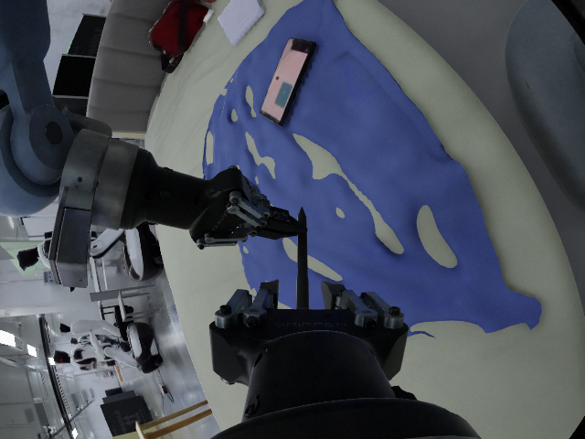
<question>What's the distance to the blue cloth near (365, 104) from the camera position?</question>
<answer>13.3 in</answer>
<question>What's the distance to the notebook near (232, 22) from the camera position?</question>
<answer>22.9 in</answer>
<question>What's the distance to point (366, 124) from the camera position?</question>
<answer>13.4 in</answer>
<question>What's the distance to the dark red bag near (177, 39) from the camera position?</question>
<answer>30.1 in</answer>
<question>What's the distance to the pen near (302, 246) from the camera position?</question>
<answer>11.5 in</answer>
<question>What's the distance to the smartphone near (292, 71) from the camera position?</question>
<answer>16.5 in</answer>
